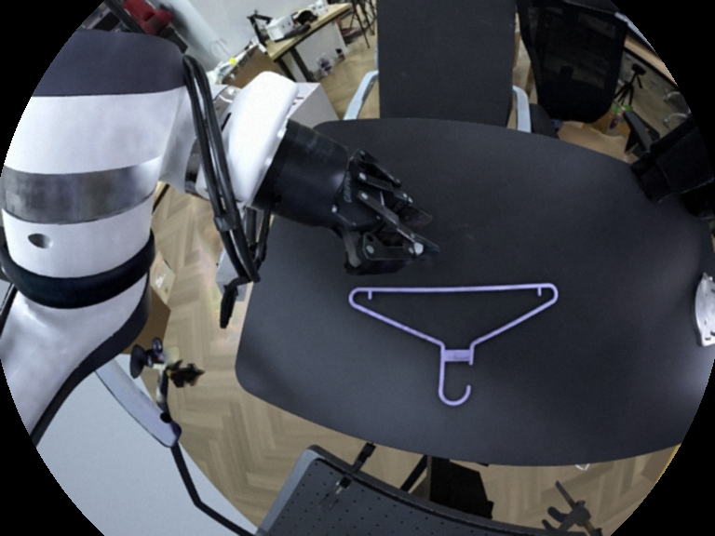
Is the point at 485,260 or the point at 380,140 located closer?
the point at 485,260

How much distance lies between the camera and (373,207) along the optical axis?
19.8 centimetres

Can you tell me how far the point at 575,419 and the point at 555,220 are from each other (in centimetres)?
38.7

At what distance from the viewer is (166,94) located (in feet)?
0.212

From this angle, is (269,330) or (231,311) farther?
(269,330)

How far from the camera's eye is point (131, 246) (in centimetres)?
8.7

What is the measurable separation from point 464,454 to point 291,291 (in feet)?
1.497

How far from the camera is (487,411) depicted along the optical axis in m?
0.345

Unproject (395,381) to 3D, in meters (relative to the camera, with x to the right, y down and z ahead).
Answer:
(0.065, 0.196, 0.404)

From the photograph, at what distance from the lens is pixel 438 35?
0.527m

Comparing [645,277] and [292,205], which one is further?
[645,277]

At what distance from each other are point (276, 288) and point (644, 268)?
826 mm

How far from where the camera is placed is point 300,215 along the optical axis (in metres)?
0.178

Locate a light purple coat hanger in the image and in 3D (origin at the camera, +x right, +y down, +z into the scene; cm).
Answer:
(447,357), at (14.9, 14.9, 38.5)

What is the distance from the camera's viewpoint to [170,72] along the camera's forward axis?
0.211ft

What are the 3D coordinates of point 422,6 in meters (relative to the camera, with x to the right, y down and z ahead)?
(0.201, -0.814, 0.468)

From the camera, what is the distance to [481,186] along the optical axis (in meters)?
0.450

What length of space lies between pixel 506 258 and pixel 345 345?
333 mm
